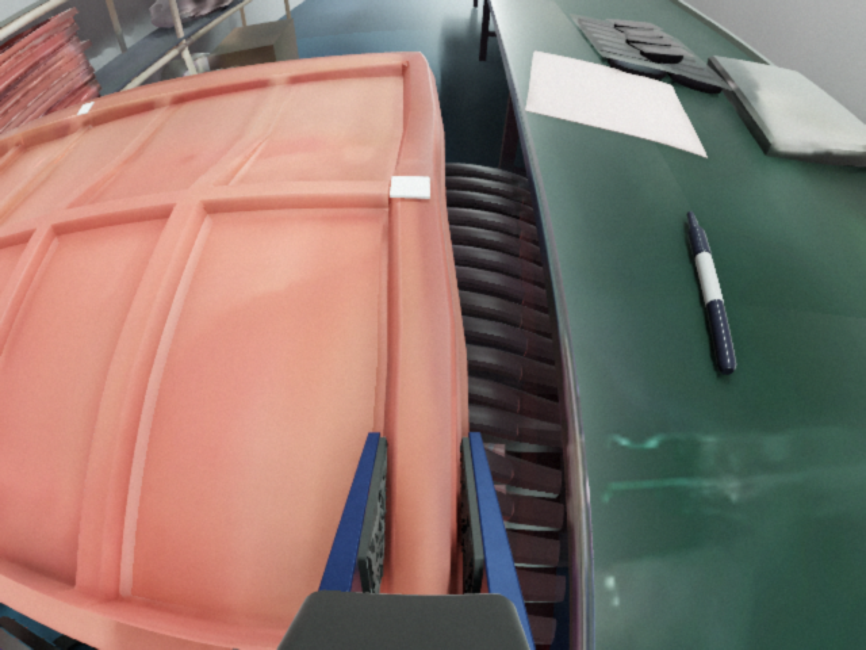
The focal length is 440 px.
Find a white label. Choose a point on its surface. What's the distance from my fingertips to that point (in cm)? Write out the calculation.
Where the fingertips would meet: pixel (424, 468), depth ≈ 13.7 cm
White label: pixel (412, 184), depth ≈ 18.7 cm
Forward = object depth - fingertip depth = 18.7 - 13.7 = 5.0 cm
Right of the fingertips ≈ -0.6 cm
Down from the fingertips ≈ -10.8 cm
Distance = sqrt(forward^2 + right^2 + down^2) = sqrt(5.0^2 + (-0.6)^2 + (-10.8)^2) = 11.9 cm
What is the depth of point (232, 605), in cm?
11.7
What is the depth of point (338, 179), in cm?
23.4
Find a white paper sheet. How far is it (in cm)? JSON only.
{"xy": [662, 119], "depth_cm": 38.9}
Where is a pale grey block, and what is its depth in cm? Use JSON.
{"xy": [828, 134], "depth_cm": 38.4}
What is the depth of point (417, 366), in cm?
13.3
